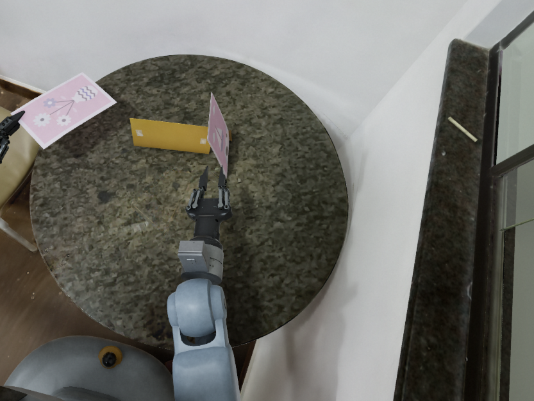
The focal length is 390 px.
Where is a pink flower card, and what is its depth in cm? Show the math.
Position in the image: (84, 102)
Edge pixels: (26, 131), (98, 85)
Apparent span = √((98 − 26)² + (131 − 85)²) = 85 px
Physical span ≈ 18.7 cm
Depth = focal length × physical span / apparent span = 390 × 18.7 / 85 = 85.8 cm
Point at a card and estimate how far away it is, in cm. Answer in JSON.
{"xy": [216, 132], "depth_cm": 87.6}
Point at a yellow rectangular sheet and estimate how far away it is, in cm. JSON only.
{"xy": [186, 133], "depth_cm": 89.6}
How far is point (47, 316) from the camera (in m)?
1.458
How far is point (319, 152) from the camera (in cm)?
102.8
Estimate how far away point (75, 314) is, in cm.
147.4
